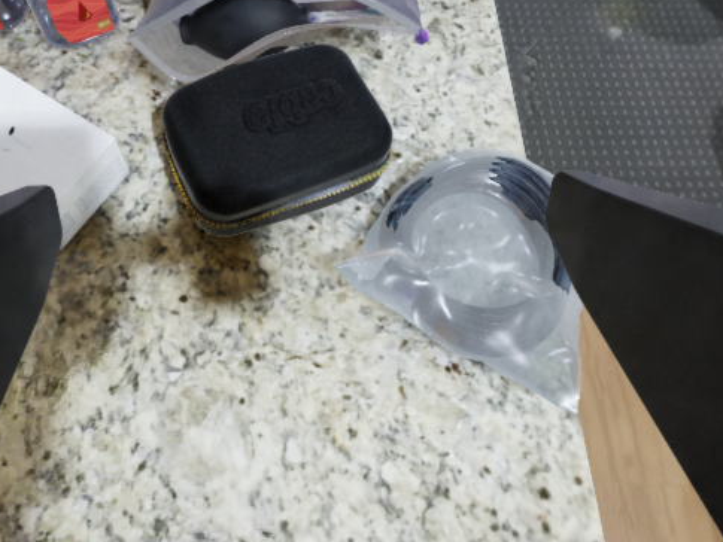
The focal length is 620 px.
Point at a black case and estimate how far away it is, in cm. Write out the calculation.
Pixel: (245, 161)
Opposite edges: (172, 171), (378, 103)
Size in pixels = √((378 − 172)² + (171 − 103)²) = 217 px
Actual size ≈ 13.5 cm
Depth = focal length × actual size ÷ size in pixels = 620 × 13.5 ÷ 217 = 38.6 cm
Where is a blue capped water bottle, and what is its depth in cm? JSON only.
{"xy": [63, 5], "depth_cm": 42.6}
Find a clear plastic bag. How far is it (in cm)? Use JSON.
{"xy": [473, 283], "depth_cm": 36.6}
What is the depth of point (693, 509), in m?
1.127
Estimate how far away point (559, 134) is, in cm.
145.6
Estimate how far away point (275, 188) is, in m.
0.363
